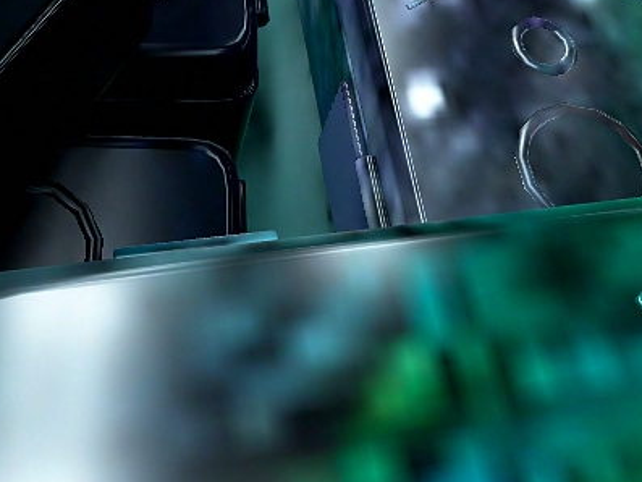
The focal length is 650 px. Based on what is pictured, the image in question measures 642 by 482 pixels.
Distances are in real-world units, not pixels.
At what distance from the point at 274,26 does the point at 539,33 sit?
3.18 inches

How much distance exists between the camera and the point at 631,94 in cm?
13.8

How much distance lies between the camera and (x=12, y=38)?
69mm

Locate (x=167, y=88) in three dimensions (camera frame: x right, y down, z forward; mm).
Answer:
(-31, -31, 127)

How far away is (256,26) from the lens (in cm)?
12.8

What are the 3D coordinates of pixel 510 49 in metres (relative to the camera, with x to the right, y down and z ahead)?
(0.039, -0.039, 0.137)

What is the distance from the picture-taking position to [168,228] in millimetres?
108

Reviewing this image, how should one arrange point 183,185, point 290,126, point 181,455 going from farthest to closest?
point 290,126 > point 183,185 > point 181,455

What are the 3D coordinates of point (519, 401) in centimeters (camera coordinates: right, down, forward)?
(1.6, 1.3, 5.5)

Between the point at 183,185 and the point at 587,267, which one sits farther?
the point at 183,185

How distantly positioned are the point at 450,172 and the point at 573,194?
24 millimetres

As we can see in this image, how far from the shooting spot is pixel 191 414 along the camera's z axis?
0.049 m

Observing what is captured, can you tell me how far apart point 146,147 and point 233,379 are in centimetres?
7.2

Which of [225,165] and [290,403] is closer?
[290,403]

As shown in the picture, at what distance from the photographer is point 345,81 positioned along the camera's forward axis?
0.144 meters

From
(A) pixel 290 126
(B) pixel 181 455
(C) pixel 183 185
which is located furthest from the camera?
(A) pixel 290 126

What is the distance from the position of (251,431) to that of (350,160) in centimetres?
9.9

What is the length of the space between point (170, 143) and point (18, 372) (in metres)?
0.072

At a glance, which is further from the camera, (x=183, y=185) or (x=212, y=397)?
(x=183, y=185)

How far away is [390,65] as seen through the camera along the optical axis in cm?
12.9

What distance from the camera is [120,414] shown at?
0.157 feet

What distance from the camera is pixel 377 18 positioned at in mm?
133
